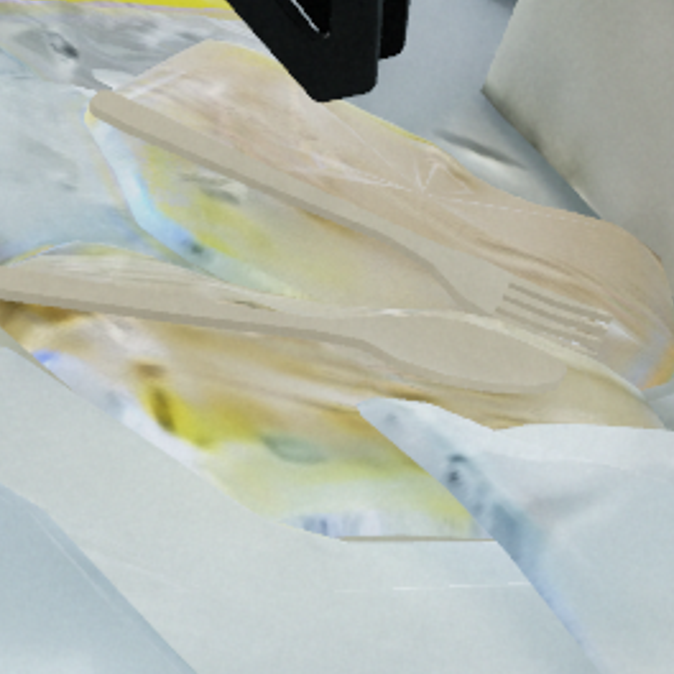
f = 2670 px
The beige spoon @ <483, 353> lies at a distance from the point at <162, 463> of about 4 in.
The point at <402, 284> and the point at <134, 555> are 7 in apart.
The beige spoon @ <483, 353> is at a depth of 22 in.
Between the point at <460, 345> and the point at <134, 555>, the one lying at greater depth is the point at <460, 345>.
